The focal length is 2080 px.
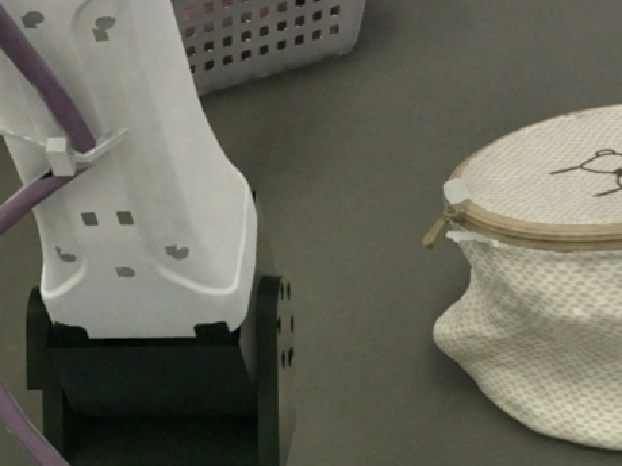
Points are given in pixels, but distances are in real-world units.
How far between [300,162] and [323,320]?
159mm

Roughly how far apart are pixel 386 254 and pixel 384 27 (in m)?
0.266

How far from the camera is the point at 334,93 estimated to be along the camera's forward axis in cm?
117.1

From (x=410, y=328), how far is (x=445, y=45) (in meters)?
0.304

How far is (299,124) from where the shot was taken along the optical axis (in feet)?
3.745

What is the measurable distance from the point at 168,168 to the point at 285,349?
0.124 metres

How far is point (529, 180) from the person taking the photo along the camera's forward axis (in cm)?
88.4

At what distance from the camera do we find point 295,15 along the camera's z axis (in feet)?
3.849

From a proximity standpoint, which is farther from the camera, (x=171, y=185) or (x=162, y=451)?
(x=162, y=451)

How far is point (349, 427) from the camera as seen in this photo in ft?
2.917

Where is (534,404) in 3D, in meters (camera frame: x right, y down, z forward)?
(0.093, 0.072, 0.868)

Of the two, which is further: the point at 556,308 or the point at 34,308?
the point at 556,308

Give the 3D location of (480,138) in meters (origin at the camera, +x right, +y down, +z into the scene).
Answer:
(0.090, -0.050, 1.106)

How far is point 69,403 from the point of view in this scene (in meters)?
0.715

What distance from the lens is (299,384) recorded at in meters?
0.921

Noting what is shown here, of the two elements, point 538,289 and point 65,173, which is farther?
point 538,289

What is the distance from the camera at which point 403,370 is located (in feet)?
3.025
